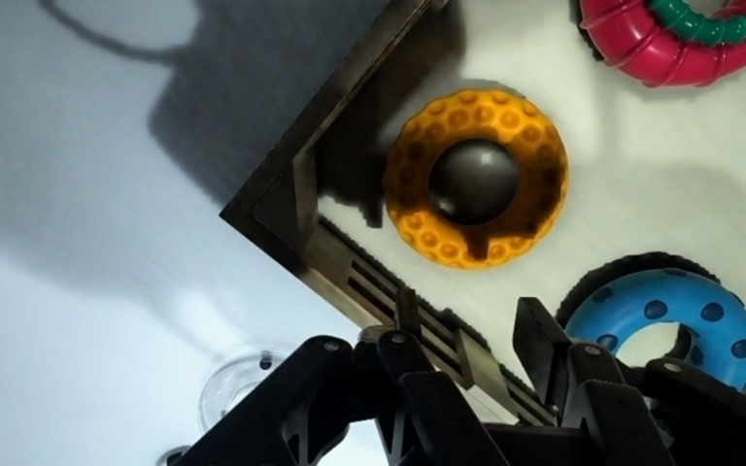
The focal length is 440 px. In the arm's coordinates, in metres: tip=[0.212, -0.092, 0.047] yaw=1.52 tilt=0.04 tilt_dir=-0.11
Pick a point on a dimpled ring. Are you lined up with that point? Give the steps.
Dimpled ring: at (490, 112)
Going straight down, the gripper lands at: (447, 263)
Gap right in the picture: about 0.010 m
Gap up in the picture: about 0.074 m
Picture right, in the arm's axes = (cos(yaw), sin(yaw)) = (cos(1.52), sin(1.52)) = (0.051, 0.999)
Picture up, in the arm's axes = (-sin(yaw), cos(yaw)) = (-0.999, 0.051)
Move = gap right * picture right + gap up * picture up = 0.010 * (0.051, 0.999) + 0.074 * (-0.999, 0.051) = (-0.073, 0.014) m
New position = tip + move = (0.212, -0.092) + (-0.073, 0.014) = (0.139, -0.078) m
Distance to move = sqrt((-0.073)^2 + 0.014^2) = 0.074 m
Lined up (within 0.02 m)? 0.074 >= 0.02, so no
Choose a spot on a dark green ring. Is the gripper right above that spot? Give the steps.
Dark green ring: at (697, 29)
Going straight down, the gripper lands at: (447, 263)
Gap right in the picture: about 0.081 m
Gap up in the picture: about 0.108 m
Picture right, in the arm's axes = (cos(yaw), sin(yaw)) = (cos(1.52), sin(1.52)) = (0.051, 0.999)
Picture up, in the arm's axes = (-sin(yaw), cos(yaw)) = (-0.999, 0.051)
Move = gap right * picture right + gap up * picture up = 0.081 * (0.051, 0.999) + 0.108 * (-0.999, 0.051) = (-0.104, 0.086) m
New position = tip + move = (0.212, -0.092) + (-0.104, 0.086) = (0.108, -0.006) m
Distance to move = sqrt((-0.104)^2 + 0.086^2) = 0.135 m
Lined up (within 0.02 m)? 0.135 >= 0.02, so no
